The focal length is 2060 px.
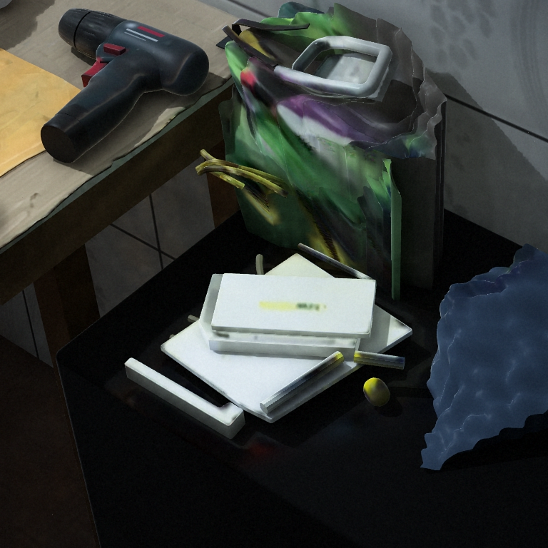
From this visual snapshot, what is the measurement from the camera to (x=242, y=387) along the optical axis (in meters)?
1.941

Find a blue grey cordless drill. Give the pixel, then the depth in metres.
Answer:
(69, 133), 2.000 metres

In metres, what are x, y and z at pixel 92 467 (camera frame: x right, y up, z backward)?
(-0.186, -0.198, -2.118)

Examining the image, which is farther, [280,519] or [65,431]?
[65,431]

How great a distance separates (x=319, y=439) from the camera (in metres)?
1.915

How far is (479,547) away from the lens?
1.801 metres

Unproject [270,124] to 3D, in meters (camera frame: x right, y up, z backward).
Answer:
(-0.003, 0.147, -2.032)

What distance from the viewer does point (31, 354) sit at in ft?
9.984

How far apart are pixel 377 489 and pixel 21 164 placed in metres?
0.489

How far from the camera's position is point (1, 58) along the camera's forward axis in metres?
2.171

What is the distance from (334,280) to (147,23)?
1.257 ft

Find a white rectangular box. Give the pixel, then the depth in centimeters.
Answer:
(336, 312), 197.5 centimeters

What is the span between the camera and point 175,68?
2.061m

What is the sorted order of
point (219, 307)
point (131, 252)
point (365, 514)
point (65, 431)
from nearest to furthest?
point (365, 514) < point (219, 307) < point (131, 252) < point (65, 431)

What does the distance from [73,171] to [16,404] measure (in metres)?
1.005

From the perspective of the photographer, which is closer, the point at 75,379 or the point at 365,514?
the point at 365,514

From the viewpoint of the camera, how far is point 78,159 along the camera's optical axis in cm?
203.5

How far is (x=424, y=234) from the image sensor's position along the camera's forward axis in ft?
6.549

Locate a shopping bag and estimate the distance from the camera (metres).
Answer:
(340, 85), 1.951 metres

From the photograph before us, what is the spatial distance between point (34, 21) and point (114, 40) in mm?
156
